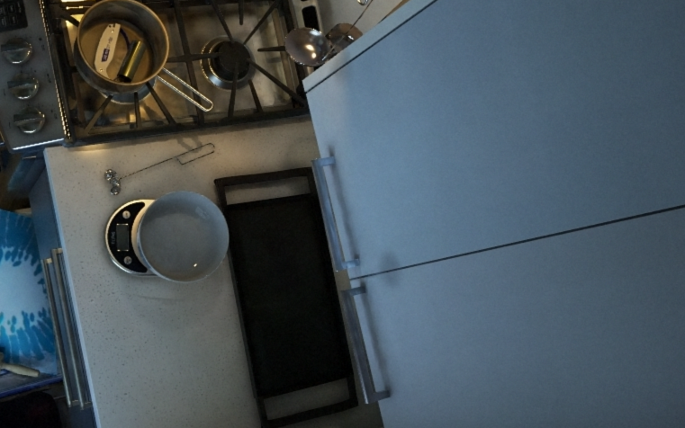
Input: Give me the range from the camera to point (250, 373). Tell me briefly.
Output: Estimated at 1.81 metres.
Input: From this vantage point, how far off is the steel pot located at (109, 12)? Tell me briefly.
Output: Depth: 1.72 metres.
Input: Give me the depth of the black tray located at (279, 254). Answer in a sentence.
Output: I'd say 1.87 metres.
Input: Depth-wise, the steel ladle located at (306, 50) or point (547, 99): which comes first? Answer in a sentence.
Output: It looks like point (547, 99) is nearer.
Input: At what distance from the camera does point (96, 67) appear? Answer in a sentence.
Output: Point (96, 67) sits about 1.71 metres away.
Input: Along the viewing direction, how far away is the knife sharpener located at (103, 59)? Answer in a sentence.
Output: It's 1.72 metres away.
